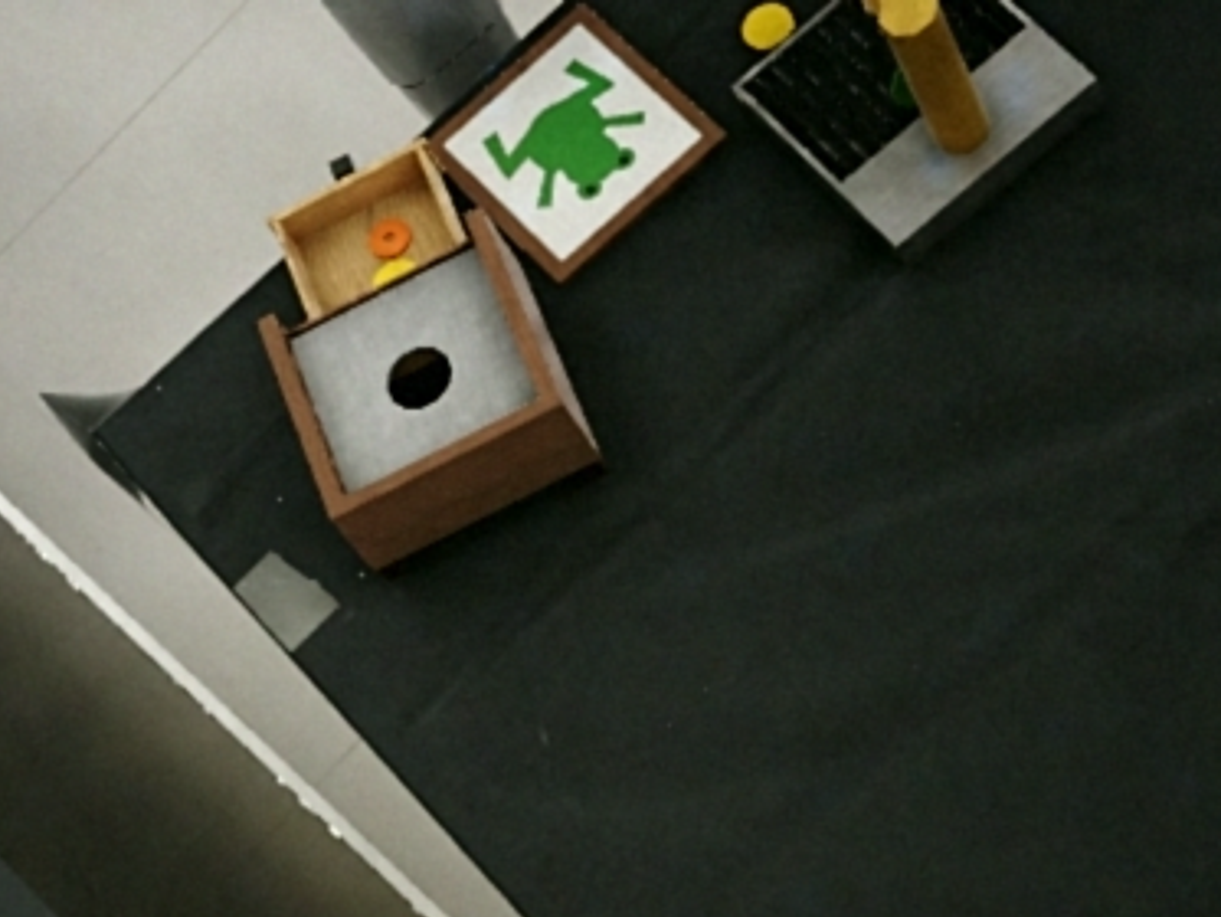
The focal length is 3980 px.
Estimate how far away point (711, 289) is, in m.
2.268
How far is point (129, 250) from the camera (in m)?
3.402
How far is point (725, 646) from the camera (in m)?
2.170
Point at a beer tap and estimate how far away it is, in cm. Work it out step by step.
Position in the image: (1026, 106)
Edge pixels: (816, 179), (1017, 10)
Size in pixels = √((1017 − 816)² + (179 − 10)²) = 263 px
Physical size ≈ 14.9 cm
Depth = focal length × physical size / size in pixels = 3980 × 14.9 / 263 = 225.5 cm
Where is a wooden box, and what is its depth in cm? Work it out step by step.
Position in the image: (499, 443)
Edge pixels: (285, 401), (533, 296)
Size in pixels = √((533 − 285)² + (401 − 296)²) = 269 px
Physical size ≈ 15.1 cm
Depth = focal length × physical size / size in pixels = 3980 × 15.1 / 269 = 223.4 cm
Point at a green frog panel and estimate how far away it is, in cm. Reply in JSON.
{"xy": [561, 201], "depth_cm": 232.5}
